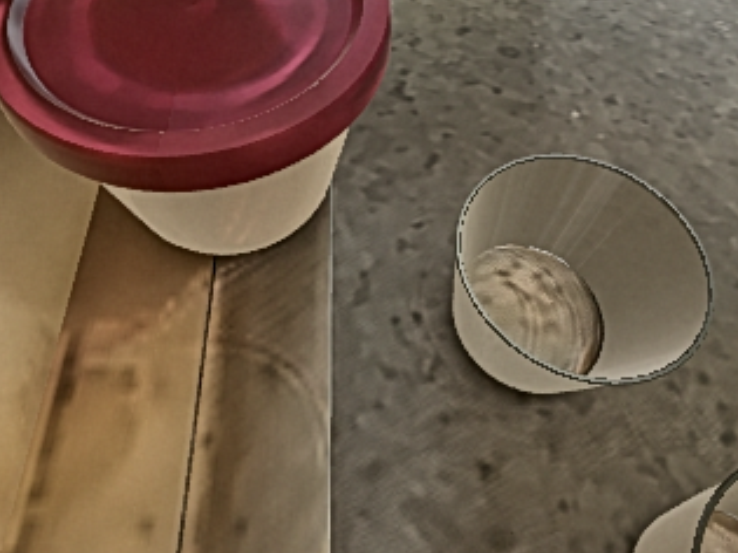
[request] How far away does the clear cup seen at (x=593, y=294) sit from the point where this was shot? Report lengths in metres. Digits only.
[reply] 0.22
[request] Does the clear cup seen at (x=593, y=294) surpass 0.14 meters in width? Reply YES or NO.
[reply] NO
